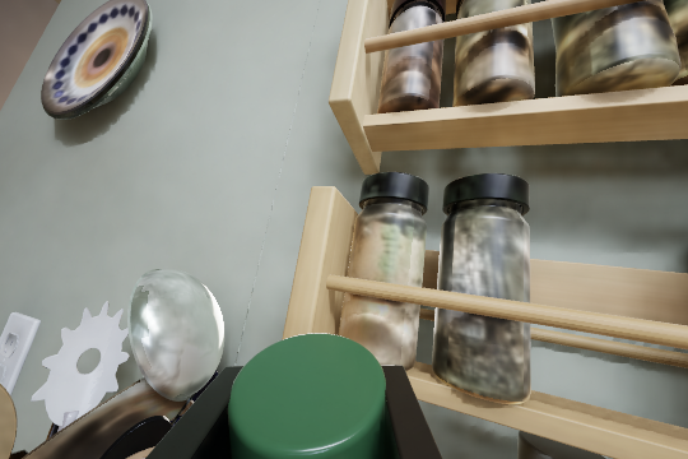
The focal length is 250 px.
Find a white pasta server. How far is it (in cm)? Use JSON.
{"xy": [101, 330], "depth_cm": 23.4}
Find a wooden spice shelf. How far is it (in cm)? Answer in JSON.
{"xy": [466, 123], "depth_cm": 15.6}
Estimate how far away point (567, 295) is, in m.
0.162
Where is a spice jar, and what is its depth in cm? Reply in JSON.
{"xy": [605, 60], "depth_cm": 12.5}
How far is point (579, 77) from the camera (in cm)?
13.4
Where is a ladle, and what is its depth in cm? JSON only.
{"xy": [180, 347], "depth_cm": 15.5}
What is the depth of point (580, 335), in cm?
15.6
